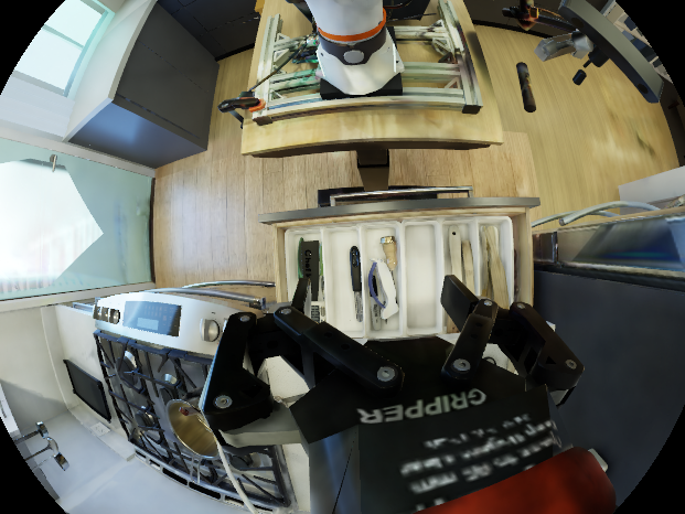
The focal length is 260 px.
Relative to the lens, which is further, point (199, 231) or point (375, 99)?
point (199, 231)

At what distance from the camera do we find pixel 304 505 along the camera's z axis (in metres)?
0.537

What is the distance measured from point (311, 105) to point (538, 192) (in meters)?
1.449

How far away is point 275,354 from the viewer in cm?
11.1

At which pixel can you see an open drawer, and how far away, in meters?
(522, 272), 0.536 meters

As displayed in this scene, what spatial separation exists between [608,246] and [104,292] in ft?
7.324

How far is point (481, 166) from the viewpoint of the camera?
1276 mm

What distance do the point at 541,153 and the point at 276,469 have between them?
6.493 ft

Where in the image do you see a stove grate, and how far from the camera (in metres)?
(130, 439), 0.623 metres

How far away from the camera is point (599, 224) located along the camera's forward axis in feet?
0.982

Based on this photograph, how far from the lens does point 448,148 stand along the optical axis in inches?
21.74

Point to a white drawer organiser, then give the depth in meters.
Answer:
(340, 257), 0.657 meters

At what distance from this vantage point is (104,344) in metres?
0.649

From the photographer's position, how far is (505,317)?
0.113m

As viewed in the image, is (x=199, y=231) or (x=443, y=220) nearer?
(x=443, y=220)

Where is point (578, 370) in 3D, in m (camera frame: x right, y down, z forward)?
(0.090, 0.043, 0.063)

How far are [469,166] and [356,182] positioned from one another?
65.9 centimetres

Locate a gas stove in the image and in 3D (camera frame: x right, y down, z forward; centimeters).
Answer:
(279,481), at (-16.7, 60.3, 49.7)

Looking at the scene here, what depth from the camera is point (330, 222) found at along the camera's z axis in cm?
57.7

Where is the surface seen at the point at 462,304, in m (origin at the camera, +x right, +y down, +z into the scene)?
(0.067, 0.027, 0.133)

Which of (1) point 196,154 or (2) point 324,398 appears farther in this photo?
(1) point 196,154
